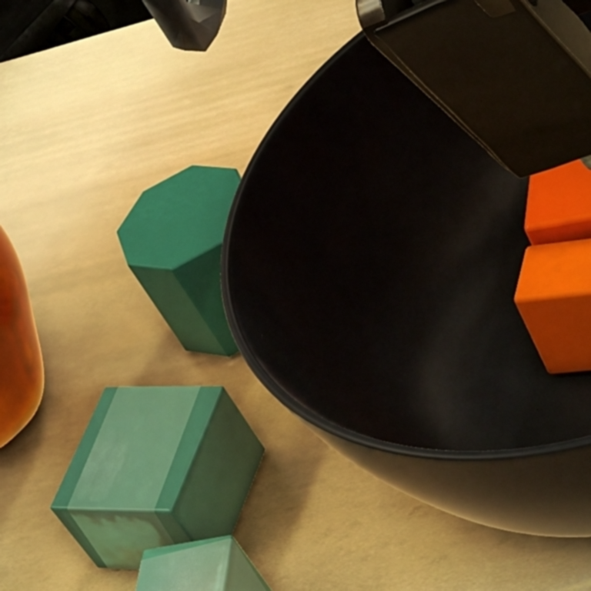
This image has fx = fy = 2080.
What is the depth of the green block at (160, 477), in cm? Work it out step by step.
True span ~ 5.2 cm
Edge pixels: (119, 568), (202, 386)
Span in pixels = sqrt((202 - 119)**2 + (568 - 386)**2) = 200 px
Distance = focal length * true span / span in pixels = 2080 * 5.2 / 200 = 54.1 cm
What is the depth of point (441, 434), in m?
0.511
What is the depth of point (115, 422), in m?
0.533
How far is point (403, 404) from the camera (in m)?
0.518
